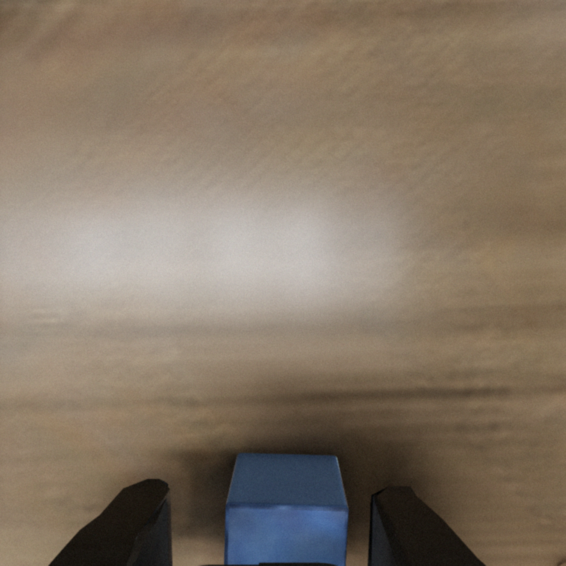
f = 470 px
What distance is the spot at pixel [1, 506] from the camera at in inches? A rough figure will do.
5 inches

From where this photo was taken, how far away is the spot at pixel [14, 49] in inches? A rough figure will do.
5 inches

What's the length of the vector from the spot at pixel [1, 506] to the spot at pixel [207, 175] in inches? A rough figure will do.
5 inches

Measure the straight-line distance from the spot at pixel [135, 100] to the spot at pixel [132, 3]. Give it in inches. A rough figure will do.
1 inch

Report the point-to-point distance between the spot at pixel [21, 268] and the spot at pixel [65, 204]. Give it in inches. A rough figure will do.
1 inch

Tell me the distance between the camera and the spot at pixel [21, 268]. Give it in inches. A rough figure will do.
5 inches

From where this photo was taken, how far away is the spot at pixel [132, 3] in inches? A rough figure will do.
5 inches

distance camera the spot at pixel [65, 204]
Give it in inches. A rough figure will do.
5 inches

